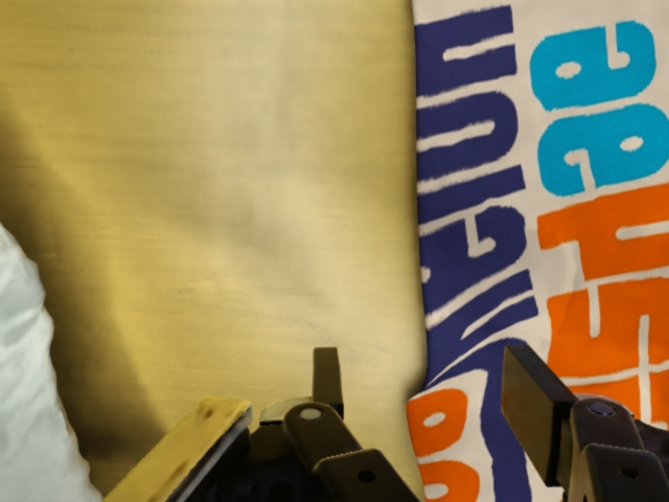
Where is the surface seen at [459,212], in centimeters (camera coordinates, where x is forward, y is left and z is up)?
(19.0, -4.1, 1.3)

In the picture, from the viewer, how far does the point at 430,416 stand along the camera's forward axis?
20.6cm

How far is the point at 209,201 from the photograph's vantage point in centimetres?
19.8

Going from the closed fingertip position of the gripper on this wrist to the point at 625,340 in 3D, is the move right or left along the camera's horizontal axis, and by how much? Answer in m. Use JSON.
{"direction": "right", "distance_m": 0.074}

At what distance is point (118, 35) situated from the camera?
0.609ft

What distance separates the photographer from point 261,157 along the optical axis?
19.4 centimetres

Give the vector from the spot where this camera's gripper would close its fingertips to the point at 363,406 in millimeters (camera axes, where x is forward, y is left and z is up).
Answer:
(45, 14, -22)

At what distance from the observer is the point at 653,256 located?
189mm

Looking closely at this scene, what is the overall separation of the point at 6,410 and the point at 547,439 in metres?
0.145

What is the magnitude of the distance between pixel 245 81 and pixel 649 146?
0.133m

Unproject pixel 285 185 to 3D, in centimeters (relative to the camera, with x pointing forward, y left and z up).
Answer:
(19.6, 1.7, 2.2)

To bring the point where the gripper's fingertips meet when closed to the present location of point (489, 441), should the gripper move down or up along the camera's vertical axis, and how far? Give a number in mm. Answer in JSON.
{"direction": "down", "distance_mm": 32}

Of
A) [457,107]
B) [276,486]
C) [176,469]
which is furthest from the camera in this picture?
[457,107]

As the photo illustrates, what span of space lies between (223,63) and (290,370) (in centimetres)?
11.1

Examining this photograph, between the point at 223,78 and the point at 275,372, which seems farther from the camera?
the point at 275,372

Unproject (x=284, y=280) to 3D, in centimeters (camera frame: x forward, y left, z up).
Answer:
(20.4, 1.8, -1.1)

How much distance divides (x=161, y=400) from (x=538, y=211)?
0.496 feet

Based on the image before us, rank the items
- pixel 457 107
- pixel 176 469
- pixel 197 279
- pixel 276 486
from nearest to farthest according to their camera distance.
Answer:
pixel 176 469
pixel 276 486
pixel 457 107
pixel 197 279

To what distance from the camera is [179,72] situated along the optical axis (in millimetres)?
188

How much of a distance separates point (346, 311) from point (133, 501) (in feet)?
0.412

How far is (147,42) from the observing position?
7.33 inches

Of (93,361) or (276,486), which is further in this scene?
(93,361)

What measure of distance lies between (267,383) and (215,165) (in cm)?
8.2

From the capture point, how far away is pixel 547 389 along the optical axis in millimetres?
136

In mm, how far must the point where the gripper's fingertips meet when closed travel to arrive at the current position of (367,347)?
42

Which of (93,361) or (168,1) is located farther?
(93,361)

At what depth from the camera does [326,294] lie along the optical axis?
8.07 inches
